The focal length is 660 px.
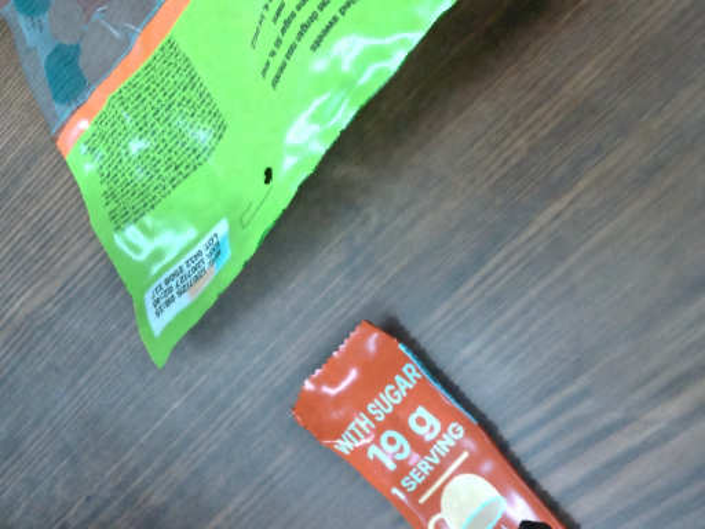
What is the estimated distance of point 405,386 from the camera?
0.173 m

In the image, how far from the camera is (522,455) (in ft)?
0.552

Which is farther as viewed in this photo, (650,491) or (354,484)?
(354,484)

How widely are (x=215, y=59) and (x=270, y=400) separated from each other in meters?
0.102

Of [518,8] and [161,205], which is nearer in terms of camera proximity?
[518,8]

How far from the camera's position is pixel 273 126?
0.173m

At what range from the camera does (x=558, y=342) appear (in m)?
0.166

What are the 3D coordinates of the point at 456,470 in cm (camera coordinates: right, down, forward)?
(2.7, 5.3, 17.0)

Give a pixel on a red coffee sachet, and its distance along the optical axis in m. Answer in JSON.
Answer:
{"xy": [371, 380], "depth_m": 0.178}

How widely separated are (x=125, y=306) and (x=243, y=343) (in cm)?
4.7

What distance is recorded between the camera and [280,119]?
0.562ft

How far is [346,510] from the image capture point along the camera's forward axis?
0.187m

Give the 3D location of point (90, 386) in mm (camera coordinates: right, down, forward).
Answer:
(-90, 42, 226)

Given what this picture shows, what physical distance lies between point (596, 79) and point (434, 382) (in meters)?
0.087

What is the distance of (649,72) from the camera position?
0.527 ft

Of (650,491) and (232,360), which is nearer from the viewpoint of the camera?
(650,491)

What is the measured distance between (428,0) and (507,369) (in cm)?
9.2

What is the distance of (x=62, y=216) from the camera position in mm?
235
